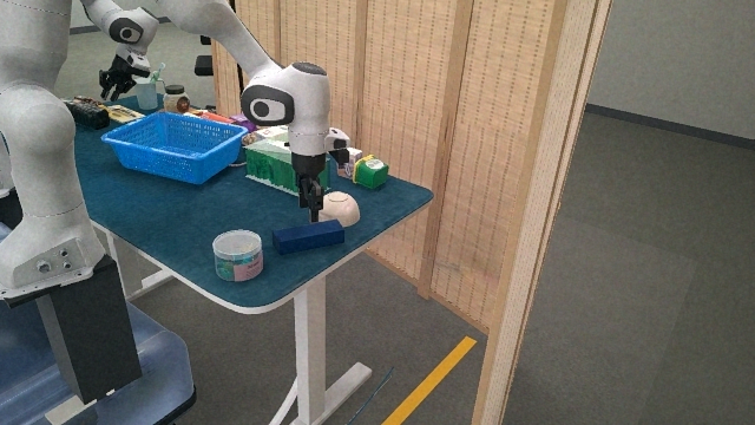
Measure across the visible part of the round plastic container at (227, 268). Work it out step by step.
Real size ≈ 9.8 cm
Opposite edges: (216, 269), (263, 262)
Size in pixels = √((263 − 216)² + (269 − 262)²) = 48 px
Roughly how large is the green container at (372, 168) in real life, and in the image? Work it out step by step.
Real size ≈ 9.4 cm
Opposite edges: (365, 186), (376, 157)
Size in pixels = √((376 − 365)² + (186 − 157)²) = 31 px
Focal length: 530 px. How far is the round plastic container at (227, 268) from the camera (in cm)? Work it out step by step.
Distance from the camera = focal length × real size ÷ size in pixels = 530 × 9.8 ÷ 48 = 108.2 cm
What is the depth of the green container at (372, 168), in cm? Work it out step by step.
Distance from the camera = focal length × real size ÷ size in pixels = 530 × 9.4 ÷ 31 = 160.7 cm
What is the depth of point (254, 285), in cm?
112.3
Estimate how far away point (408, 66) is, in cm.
206.2
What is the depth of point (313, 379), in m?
1.64
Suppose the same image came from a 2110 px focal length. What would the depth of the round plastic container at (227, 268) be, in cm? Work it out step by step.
Distance from the camera = focal length × real size ÷ size in pixels = 2110 × 9.8 ÷ 48 = 430.8 cm
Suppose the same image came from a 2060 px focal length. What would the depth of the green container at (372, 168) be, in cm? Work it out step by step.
Distance from the camera = focal length × real size ÷ size in pixels = 2060 × 9.4 ÷ 31 = 624.6 cm
